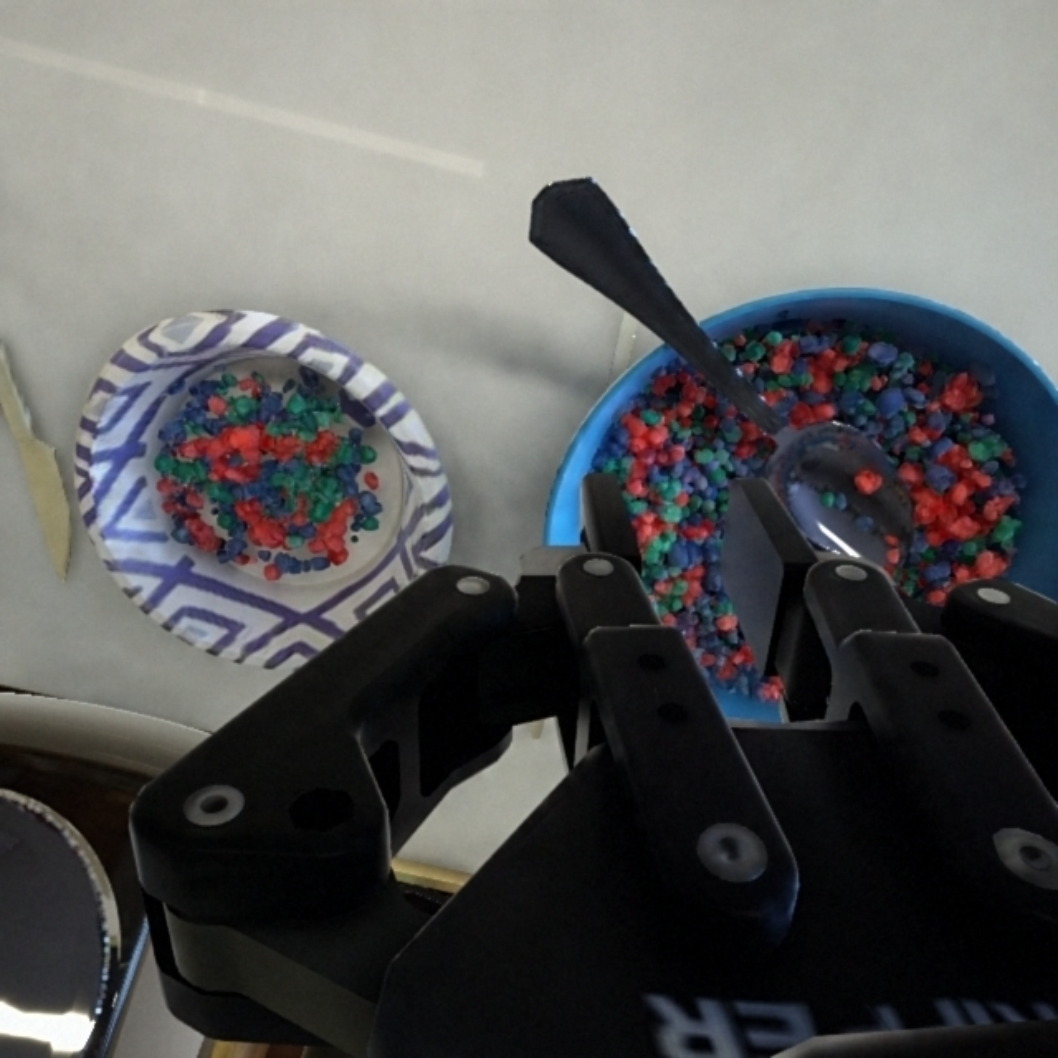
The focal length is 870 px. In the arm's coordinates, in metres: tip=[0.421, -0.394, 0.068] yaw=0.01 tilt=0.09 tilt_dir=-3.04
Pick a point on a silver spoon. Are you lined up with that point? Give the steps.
Silver spoon: pixel (835, 453)
Where the gripper would land: (641, 369)
Offset right in the picture ≈ 0.073 m
Offset up in the picture ≈ -0.037 m
Picture right, in the arm's axes = (cos(yaw), sin(yaw)) = (cos(0.01), sin(0.01)) = (1.000, 0.010)
Picture up, in the arm's axes = (-sin(yaw), cos(yaw)) = (-0.010, 1.000)
Move = offset right × picture right + offset up × picture up = 0.073 × (1.000, 0.010) + (-0.037) × (-0.010, 1.000) = (0.073, -0.036) m
Goal = tip + move = (0.421, -0.394) + (0.073, -0.036) = (0.494, -0.430) m
Distance to move = √(0.073² + (-0.036)²) = 0.081 m
Lined up (within 0.02 m)? 0.081 ≥ 0.02, so no
